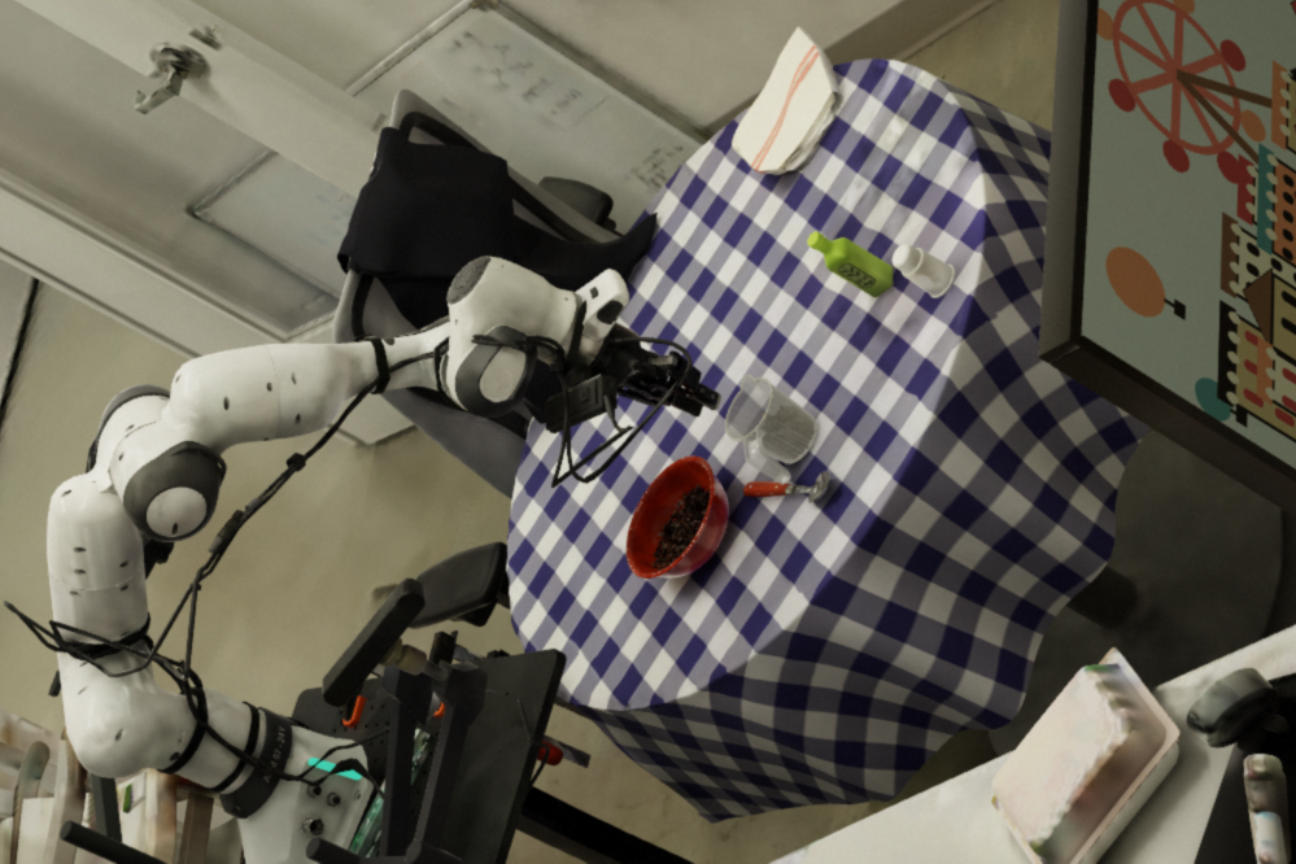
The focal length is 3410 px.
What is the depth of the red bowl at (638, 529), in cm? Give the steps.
Real span ≈ 15.5 cm
Opposite edges: (651, 578), (708, 464)
Span in pixels = √((708 - 651)² + (578 - 464)²) = 127 px
Depth = focal length × real span / span in pixels = 3410 × 15.5 / 127 = 416.2 cm
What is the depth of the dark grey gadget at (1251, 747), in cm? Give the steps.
Real span ≈ 14.4 cm
Opposite edges: (1217, 679), (1289, 821)
Span in pixels = √((1289 - 1217)² + (821 - 679)²) = 159 px
Depth = focal length × real span / span in pixels = 3410 × 14.4 / 159 = 308.8 cm
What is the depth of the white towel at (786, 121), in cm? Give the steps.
Real span ≈ 17.7 cm
Opposite edges: (757, 171), (826, 54)
Span in pixels = √((826 - 757)² + (171 - 54)²) = 136 px
Depth = focal length × real span / span in pixels = 3410 × 17.7 / 136 = 443.8 cm
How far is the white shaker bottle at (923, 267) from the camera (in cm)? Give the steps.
Real span ≈ 7.9 cm
Opposite edges: (897, 248), (950, 287)
Span in pixels = √((950 - 897)² + (287 - 248)²) = 66 px
Depth = focal length × real span / span in pixels = 3410 × 7.9 / 66 = 408.2 cm
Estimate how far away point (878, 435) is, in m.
4.00
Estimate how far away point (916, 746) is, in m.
4.12
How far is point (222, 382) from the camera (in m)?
3.85
